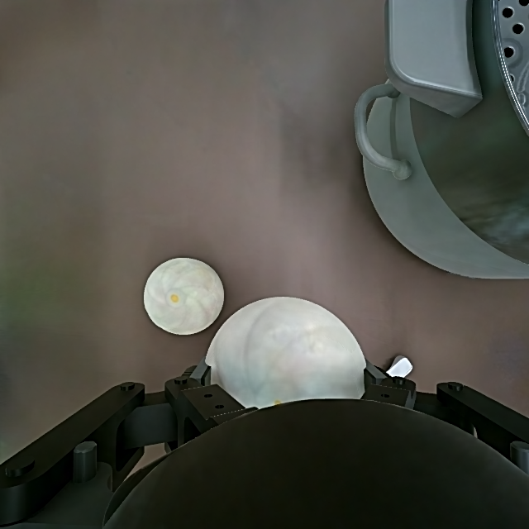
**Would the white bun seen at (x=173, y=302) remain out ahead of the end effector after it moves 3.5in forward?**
yes

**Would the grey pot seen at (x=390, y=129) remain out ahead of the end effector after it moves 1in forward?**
yes

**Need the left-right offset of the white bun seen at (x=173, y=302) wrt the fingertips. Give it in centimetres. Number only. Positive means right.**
-9.6

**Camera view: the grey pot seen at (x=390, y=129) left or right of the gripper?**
right

